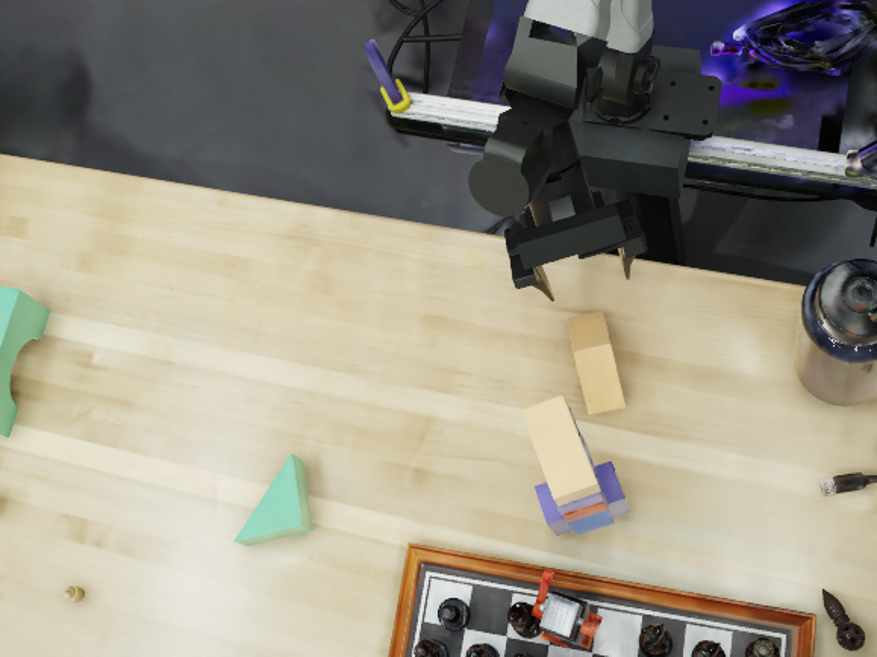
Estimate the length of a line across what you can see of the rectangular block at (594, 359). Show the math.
True size: about 10.0 cm
Edge pixels: (584, 314), (606, 411)
Size in the image = sqrt((606 - 584)^2 + (411 - 314)^2) = 99 px
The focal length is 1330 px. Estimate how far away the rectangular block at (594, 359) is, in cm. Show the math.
Depth = focal length * true size / size in the image = 1330 * 10.0 / 99 = 134.3 cm
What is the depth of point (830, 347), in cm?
110.2
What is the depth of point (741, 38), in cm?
150.1
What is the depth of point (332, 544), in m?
1.328
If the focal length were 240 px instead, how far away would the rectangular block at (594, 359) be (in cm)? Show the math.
Depth = focal length * true size / size in the image = 240 * 10.0 / 99 = 24.2 cm
